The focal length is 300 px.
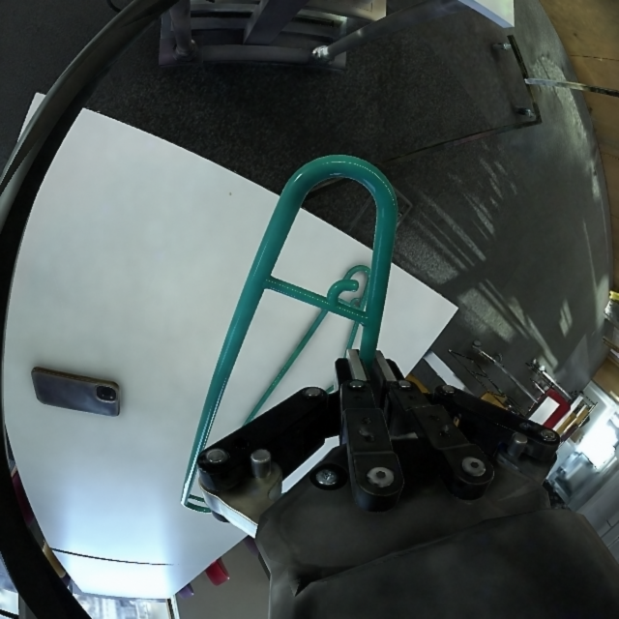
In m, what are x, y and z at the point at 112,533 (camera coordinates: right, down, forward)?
(-0.632, 0.719, 0.636)

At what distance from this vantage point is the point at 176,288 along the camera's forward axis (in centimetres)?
35.0

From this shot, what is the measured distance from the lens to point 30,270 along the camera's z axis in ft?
0.85

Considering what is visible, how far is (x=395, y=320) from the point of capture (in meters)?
0.51

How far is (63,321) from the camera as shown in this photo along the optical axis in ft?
1.02

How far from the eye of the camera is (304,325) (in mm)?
447

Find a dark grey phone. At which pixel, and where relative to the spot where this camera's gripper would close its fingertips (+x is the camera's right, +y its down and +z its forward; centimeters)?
(56, 390), offset (-41.8, 9.4, 17.5)

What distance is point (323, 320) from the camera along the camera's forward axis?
455mm

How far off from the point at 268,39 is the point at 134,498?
129.0cm

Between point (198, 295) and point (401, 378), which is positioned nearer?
point (401, 378)

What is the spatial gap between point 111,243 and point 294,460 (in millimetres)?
321

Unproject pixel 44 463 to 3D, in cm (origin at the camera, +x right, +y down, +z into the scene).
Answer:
(-57.2, 33.3, 41.2)

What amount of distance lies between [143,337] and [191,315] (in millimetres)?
77

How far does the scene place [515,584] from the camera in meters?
0.02

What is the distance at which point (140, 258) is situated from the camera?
1.033ft

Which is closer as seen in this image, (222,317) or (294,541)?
(294,541)

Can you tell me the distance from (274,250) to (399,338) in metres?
0.46

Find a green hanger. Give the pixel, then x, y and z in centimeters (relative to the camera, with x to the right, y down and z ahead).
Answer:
(380, 250), at (2.9, -2.4, 11.9)
